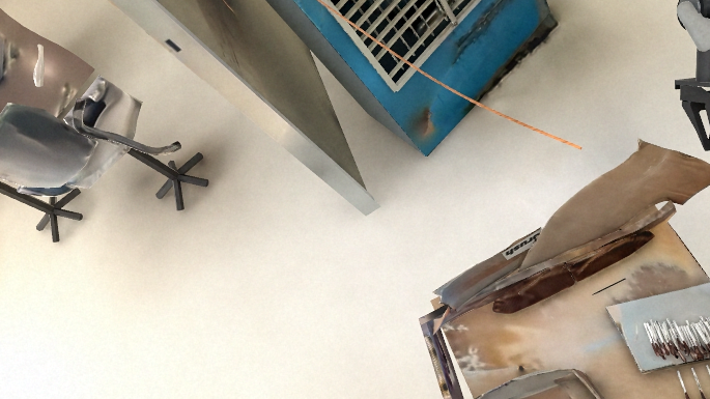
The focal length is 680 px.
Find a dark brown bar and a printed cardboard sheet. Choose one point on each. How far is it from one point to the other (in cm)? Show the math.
Dark brown bar: pixel (596, 263), depth ≈ 126.6 cm
Printed cardboard sheet: pixel (466, 287), depth ≈ 127.9 cm
Offset in the image plane ≈ 24.3 cm
Depth offset = 127.9 - 126.6 = 1.3 cm
Distance = sqrt(offset in the image plane^2 + depth offset^2) = sqrt(24.3^2 + 1.3^2) = 24.3 cm
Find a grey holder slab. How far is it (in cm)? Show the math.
Pixel: (684, 304)
Edges: (674, 290), (692, 364)
Span in the image = sqrt((692 - 674)^2 + (364 - 290)^2) = 76 px
Actual span ≈ 12.8 cm
Distance from the camera = focal length * actual span / span in the image = 680 * 12.8 / 76 = 114.5 cm
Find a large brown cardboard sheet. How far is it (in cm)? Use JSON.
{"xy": [657, 169], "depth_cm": 118.3}
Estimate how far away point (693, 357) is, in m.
1.140
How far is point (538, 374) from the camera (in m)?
1.210
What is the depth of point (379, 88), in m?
2.075
